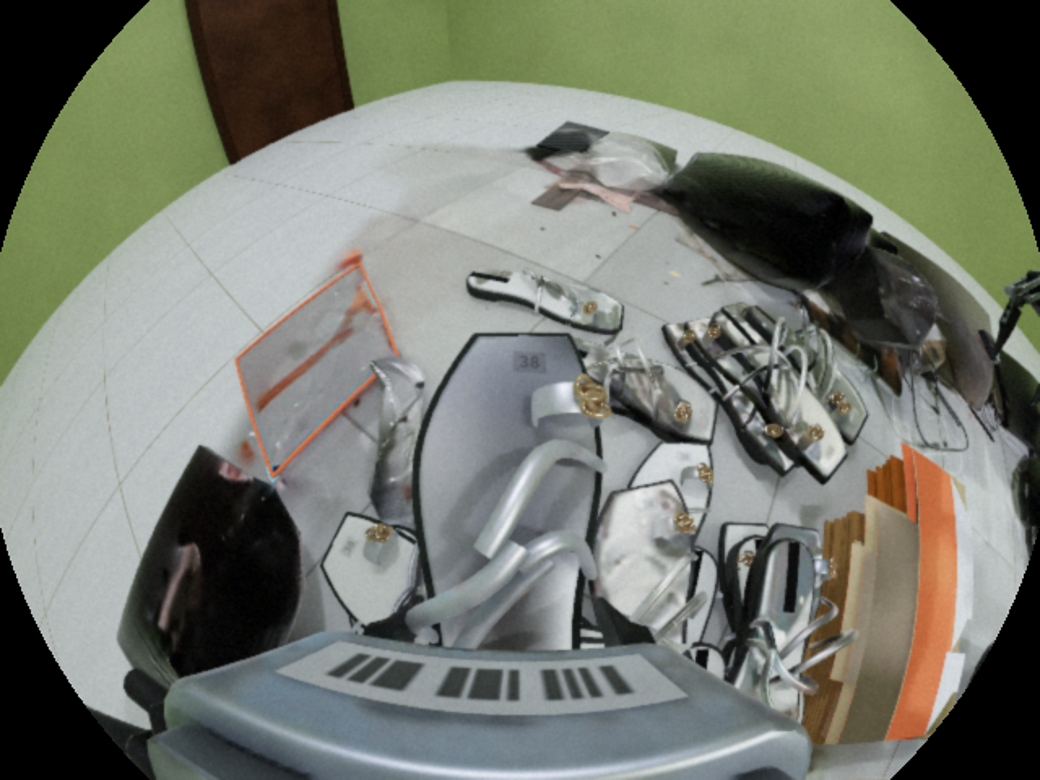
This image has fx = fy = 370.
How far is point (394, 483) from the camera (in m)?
0.36
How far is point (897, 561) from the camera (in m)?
0.22
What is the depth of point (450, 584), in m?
0.14
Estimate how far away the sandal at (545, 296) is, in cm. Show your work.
Real size ≈ 24.5 cm
Opposite edges: (471, 273), (623, 320)
Size in the image = sqrt((623 - 471)^2 + (320 - 273)^2) = 159 px
Depth = focal length * real size / size in the image = 370 * 24.5 / 159 = 57.0 cm
